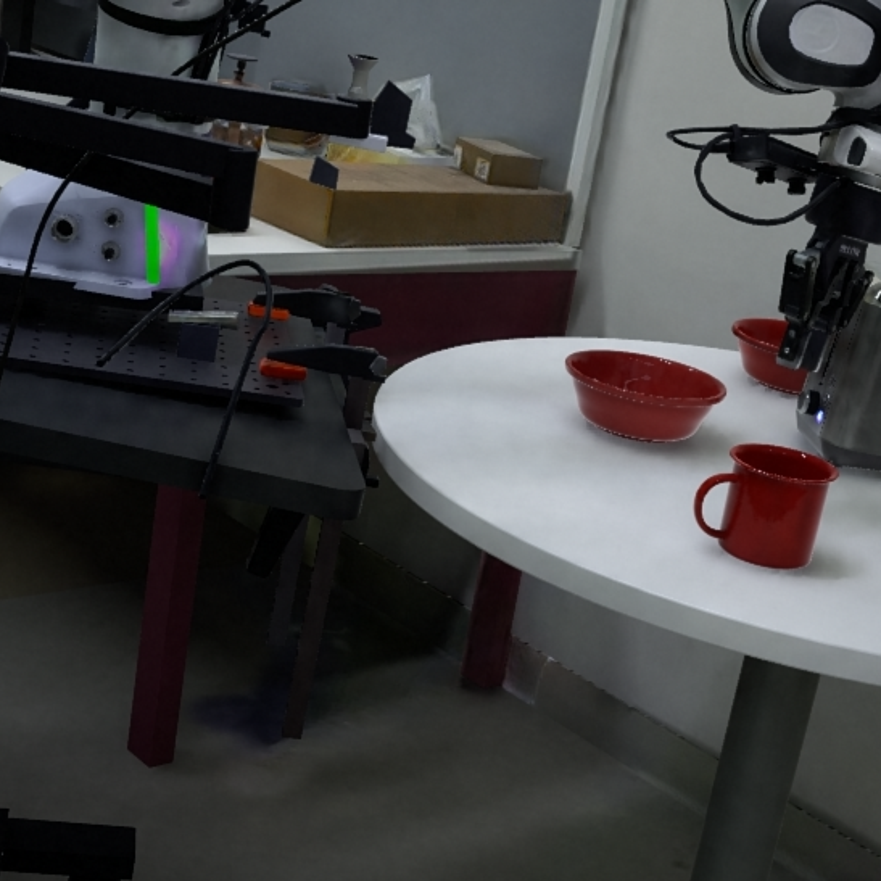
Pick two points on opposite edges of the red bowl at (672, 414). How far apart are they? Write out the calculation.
Physical span ≈ 13.7 cm
Edge pixels: (573, 386), (711, 409)
Apparent span = √((711 − 573)² + (409 − 386)²) = 140 px
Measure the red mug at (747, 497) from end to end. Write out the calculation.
Physical span ≈ 10.2 cm
Edge pixels: (702, 483), (819, 521)
Apparent span = √((819 − 702)² + (521 − 483)²) = 123 px
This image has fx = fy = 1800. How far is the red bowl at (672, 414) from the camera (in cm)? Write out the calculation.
Depth = focal length × physical span / apparent span = 1800 × 13.7 / 140 = 176.1 cm
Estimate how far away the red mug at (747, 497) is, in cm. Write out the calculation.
Depth = focal length × physical span / apparent span = 1800 × 10.2 / 123 = 149.3 cm
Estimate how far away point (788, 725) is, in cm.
184.0
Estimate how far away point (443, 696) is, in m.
2.890
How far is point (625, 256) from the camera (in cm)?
268.2
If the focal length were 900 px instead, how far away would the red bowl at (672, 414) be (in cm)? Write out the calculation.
Depth = focal length × physical span / apparent span = 900 × 13.7 / 140 = 88.1 cm
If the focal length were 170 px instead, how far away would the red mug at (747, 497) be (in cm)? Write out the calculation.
Depth = focal length × physical span / apparent span = 170 × 10.2 / 123 = 14.1 cm
